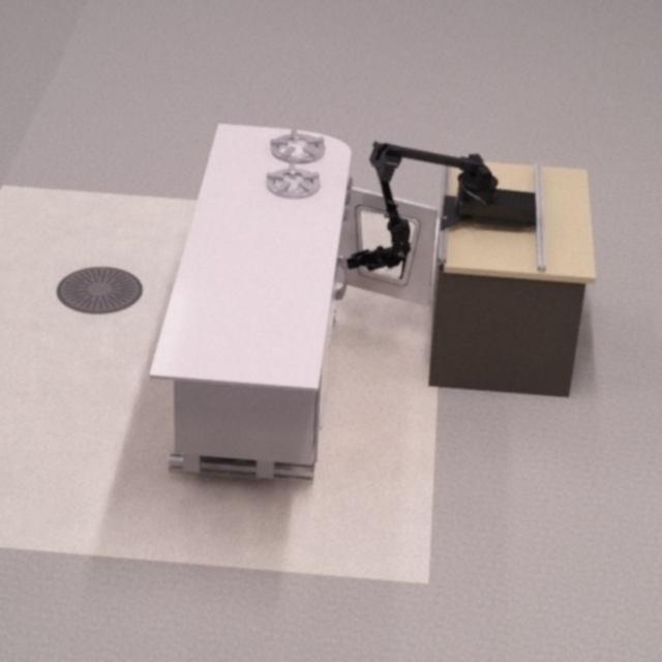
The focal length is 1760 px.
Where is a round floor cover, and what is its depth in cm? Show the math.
Location: (90, 293)
Opposite edges: (55, 290), (142, 290)
Apparent size = 142 − 55 = 87 px
Actual size ≈ 23.1 cm
Distance from the camera = focal length × actual size ÷ apparent size = 1760 × 23.1 ÷ 87 = 467.3 cm
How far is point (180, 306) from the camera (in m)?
3.811
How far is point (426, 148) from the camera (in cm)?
545.0
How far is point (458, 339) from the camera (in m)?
4.347
